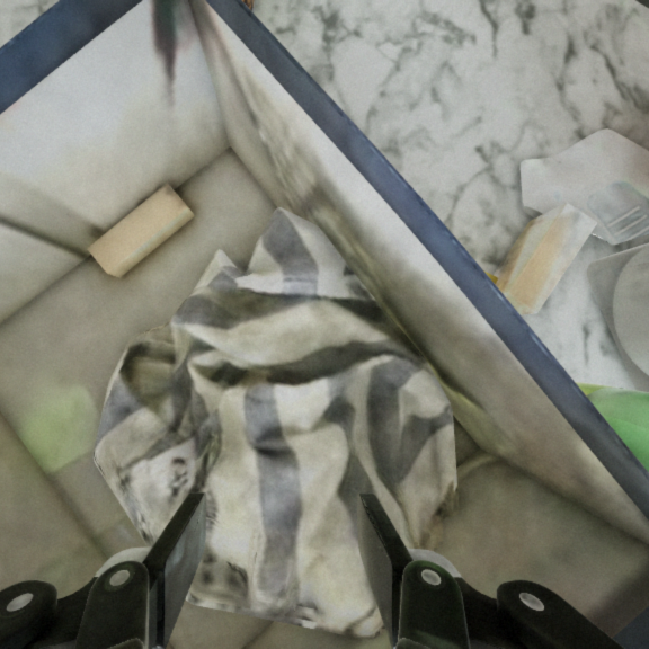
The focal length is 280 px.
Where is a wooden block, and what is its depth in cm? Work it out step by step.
Location: (166, 221)
Opposite edges: (100, 265), (181, 198)
Span in the image = sqrt((181 - 100)^2 + (265 - 198)^2) = 105 px
True span ≈ 7.5 cm
Distance = focal length * true span / span in the image = 280 * 7.5 / 105 = 20.0 cm
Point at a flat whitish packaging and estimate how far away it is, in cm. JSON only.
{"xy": [611, 188], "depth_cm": 20.8}
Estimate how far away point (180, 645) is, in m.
0.20
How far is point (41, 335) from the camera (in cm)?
21.6
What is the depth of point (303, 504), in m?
0.13
